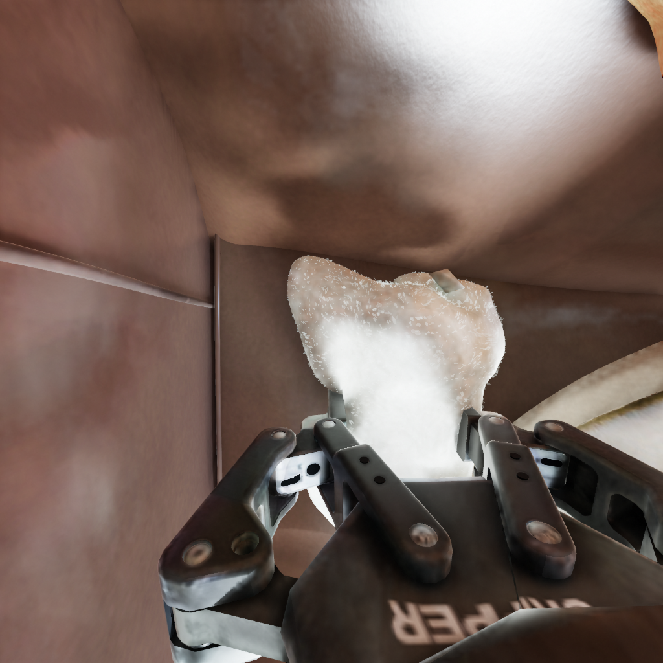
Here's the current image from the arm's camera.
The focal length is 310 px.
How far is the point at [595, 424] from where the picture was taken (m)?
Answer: Somewhere near 0.146 meters.
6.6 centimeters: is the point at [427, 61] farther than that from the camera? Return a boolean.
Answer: True
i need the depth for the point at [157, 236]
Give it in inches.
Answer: It's roughly 5.3 inches from the lens.
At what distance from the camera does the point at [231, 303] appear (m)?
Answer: I'd say 0.240 meters.
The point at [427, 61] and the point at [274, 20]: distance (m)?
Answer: About 0.059 meters, straight-line.
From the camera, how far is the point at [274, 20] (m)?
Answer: 0.112 meters.
